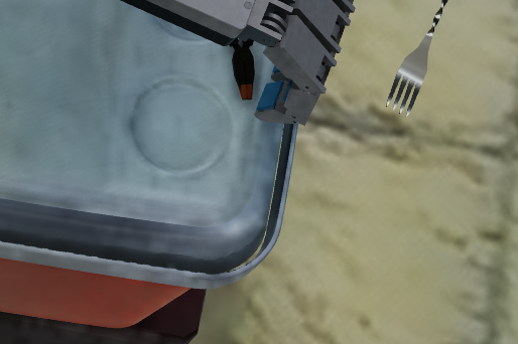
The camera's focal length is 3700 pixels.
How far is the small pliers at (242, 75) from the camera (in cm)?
272.3
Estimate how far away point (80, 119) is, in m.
2.65
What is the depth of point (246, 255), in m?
2.70
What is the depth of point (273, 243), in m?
2.68
